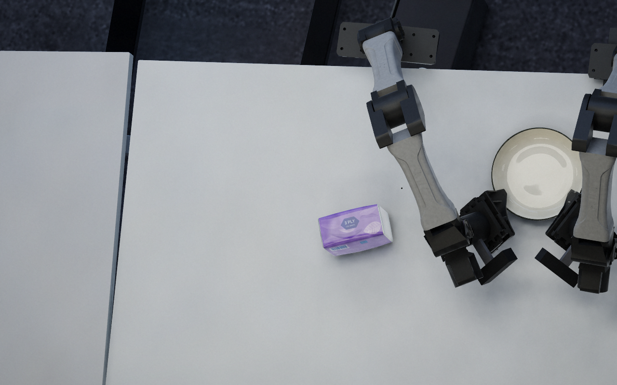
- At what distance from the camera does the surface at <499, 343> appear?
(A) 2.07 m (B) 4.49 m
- B
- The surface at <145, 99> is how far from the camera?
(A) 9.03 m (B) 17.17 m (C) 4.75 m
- C
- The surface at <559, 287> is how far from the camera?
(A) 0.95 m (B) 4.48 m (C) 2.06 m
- B
